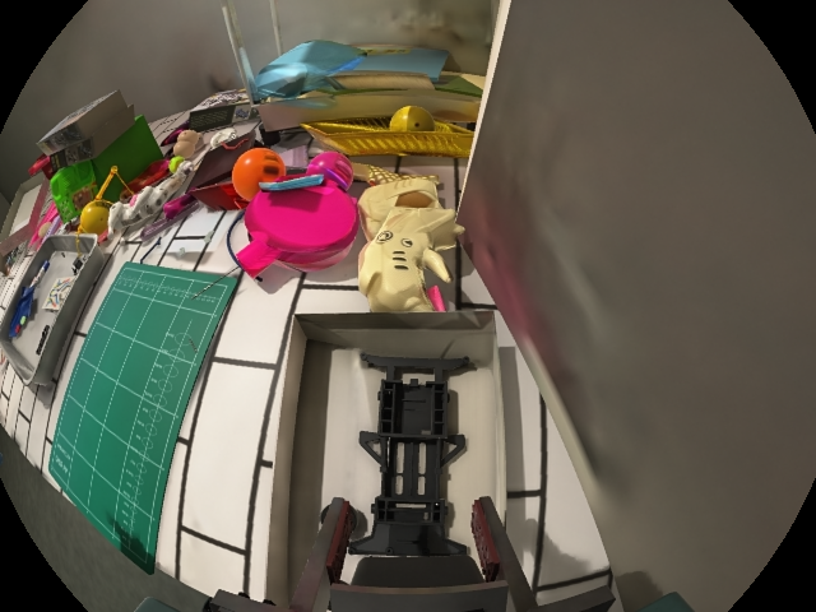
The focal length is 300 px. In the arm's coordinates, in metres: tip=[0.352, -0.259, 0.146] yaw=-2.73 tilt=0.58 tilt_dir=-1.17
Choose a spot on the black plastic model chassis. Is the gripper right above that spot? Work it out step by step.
Black plastic model chassis: at (388, 533)
Spot straight below the gripper: (410, 500)
Gap right in the picture ~ -0.014 m
Gap up in the picture ~ -0.025 m
Picture right, in the arm's axes = (cos(yaw), sin(yaw)) = (cos(-2.73), sin(-2.73)) = (-0.916, -0.400)
Picture up, in the arm's axes = (-sin(yaw), cos(yaw)) = (0.400, -0.916)
Move = gap right * picture right + gap up * picture up = -0.014 * (-0.916, -0.400) + (-0.025) * (0.400, -0.916) = (0.003, 0.029) m
Goal = tip + move = (0.352, -0.259) + (0.003, 0.029) = (0.355, -0.230) m
Distance to move = sqrt(0.003**2 + 0.029**2) = 0.029 m
Lined up (within 0.02 m)? 0.029 >= 0.02, so no
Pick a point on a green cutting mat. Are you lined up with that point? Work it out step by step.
Green cutting mat: at (124, 495)
Spot straight below the gripper: (410, 500)
Gap right in the picture ~ -0.259 m
Gap up in the picture ~ -0.051 m
Picture right, in the arm's axes = (cos(yaw), sin(yaw)) = (cos(-2.73), sin(-2.73)) = (-0.916, -0.400)
Picture up, in the arm's axes = (-sin(yaw), cos(yaw)) = (0.400, -0.916)
Move = gap right * picture right + gap up * picture up = -0.259 * (-0.916, -0.400) + (-0.051) * (0.400, -0.916) = (0.217, 0.150) m
Goal = tip + move = (0.352, -0.259) + (0.217, 0.150) = (0.569, -0.109) m
Distance to move = sqrt(0.217**2 + 0.150**2) = 0.264 m
Lined up (within 0.02 m)? 0.264 >= 0.02, so no
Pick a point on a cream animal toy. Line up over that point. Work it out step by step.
Cream animal toy: at (423, 231)
Spot straight below the gripper: (410, 500)
Gap right in the picture ~ 0.011 m
Gap up in the picture ~ 0.195 m
Picture right, in the arm's axes = (cos(yaw), sin(yaw)) = (cos(-2.73), sin(-2.73)) = (-0.916, -0.400)
Picture up, in the arm's axes = (-sin(yaw), cos(yaw)) = (0.400, -0.916)
Move = gap right * picture right + gap up * picture up = 0.011 * (-0.916, -0.400) + 0.195 * (0.400, -0.916) = (0.068, -0.183) m
Goal = tip + move = (0.352, -0.259) + (0.068, -0.183) = (0.420, -0.442) m
Distance to move = sqrt(0.068**2 + (-0.183)**2) = 0.195 m
Already lined up (within 0.02 m)? 0.195 >= 0.02, so no
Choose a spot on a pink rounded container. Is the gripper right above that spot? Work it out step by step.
Pink rounded container: at (305, 225)
Spot straight below the gripper: (410, 500)
Gap right in the picture ~ -0.092 m
Gap up in the picture ~ 0.210 m
Picture right, in the arm's axes = (cos(yaw), sin(yaw)) = (cos(-2.73), sin(-2.73)) = (-0.916, -0.400)
Picture up, in the arm's axes = (-sin(yaw), cos(yaw)) = (0.400, -0.916)
Move = gap right * picture right + gap up * picture up = -0.092 * (-0.916, -0.400) + 0.210 * (0.400, -0.916) = (0.168, -0.156) m
Goal = tip + move = (0.352, -0.259) + (0.168, -0.156) = (0.520, -0.415) m
Distance to move = sqrt(0.168**2 + (-0.156)**2) = 0.229 m
Lined up (within 0.02 m)? 0.229 >= 0.02, so no
